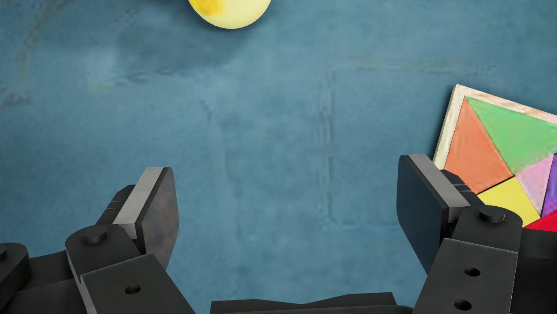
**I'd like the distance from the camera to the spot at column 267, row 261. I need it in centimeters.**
about 37.4 cm

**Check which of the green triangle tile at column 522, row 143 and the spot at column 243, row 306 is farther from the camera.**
the green triangle tile at column 522, row 143

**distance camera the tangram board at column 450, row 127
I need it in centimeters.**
about 38.9 cm

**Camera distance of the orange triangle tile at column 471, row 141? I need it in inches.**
about 15.2 in

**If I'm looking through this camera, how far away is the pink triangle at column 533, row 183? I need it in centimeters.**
about 37.8 cm

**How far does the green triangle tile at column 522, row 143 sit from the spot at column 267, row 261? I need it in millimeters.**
about 216 mm

